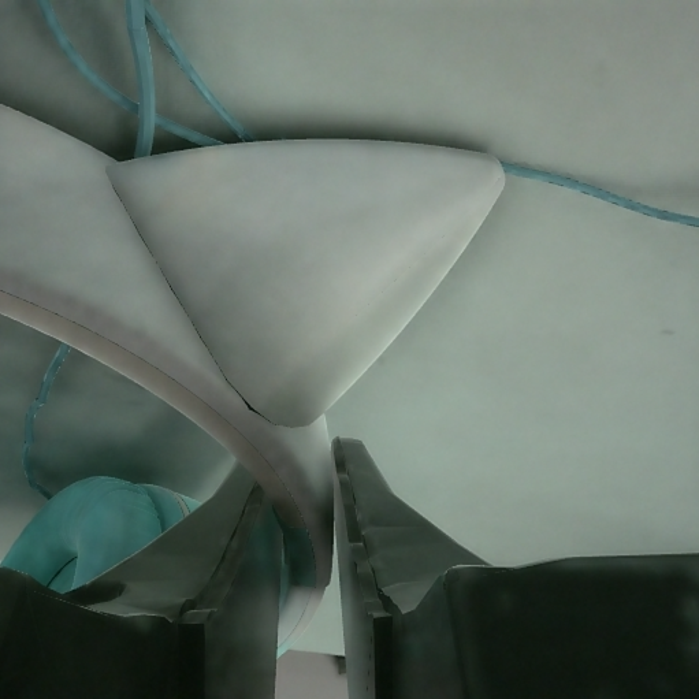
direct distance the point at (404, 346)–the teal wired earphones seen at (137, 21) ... 82 mm
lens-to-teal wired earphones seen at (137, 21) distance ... 71 mm
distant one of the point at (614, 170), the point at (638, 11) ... the point at (614, 170)
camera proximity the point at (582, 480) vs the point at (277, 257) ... the point at (277, 257)
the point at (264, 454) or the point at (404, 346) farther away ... the point at (404, 346)
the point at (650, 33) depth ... 81 mm
